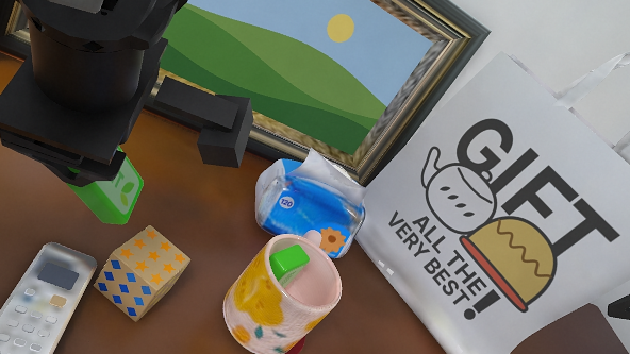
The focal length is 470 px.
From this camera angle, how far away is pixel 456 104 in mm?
652

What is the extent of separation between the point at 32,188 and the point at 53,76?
29.0cm

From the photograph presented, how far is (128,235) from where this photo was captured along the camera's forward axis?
20.12 inches

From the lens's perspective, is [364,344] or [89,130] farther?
[364,344]

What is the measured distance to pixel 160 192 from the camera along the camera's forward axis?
58.3 centimetres

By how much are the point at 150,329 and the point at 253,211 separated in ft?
0.801

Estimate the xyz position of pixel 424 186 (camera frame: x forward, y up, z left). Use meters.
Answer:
(0.686, -0.014, -0.160)

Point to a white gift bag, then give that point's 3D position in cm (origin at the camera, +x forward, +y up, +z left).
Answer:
(528,178), at (60.4, -0.1, -27.5)

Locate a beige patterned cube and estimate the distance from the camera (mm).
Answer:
(148,276), 424 mm

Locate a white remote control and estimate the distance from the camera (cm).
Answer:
(59, 281), 41.3 cm

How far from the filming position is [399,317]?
682 millimetres

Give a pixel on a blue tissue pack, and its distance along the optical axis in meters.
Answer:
(317, 196), 0.636 meters

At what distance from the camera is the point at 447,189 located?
667 mm

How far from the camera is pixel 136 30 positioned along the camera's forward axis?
0.751 ft

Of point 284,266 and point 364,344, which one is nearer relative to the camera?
point 284,266

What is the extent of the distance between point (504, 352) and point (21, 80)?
2.065 feet

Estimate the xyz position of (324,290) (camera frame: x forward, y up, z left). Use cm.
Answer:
(51.4, -12.5, -1.0)

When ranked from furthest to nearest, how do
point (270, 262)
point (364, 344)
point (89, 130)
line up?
point (364, 344)
point (270, 262)
point (89, 130)

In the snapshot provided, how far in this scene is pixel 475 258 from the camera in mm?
648

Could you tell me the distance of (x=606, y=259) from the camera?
0.552 m

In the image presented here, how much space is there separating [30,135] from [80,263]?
0.715 ft
